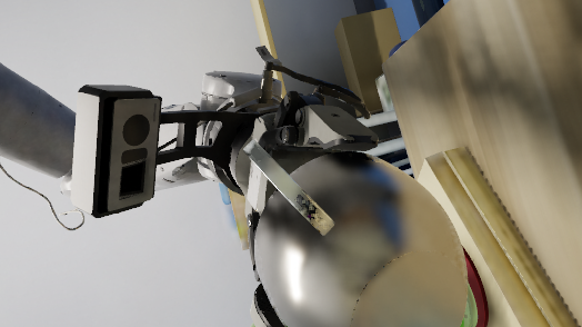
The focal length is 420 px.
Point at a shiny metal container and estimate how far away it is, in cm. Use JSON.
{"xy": [328, 274], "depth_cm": 13.6}
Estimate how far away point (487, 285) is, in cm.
33.5
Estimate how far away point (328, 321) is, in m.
0.14
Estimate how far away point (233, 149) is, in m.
0.29
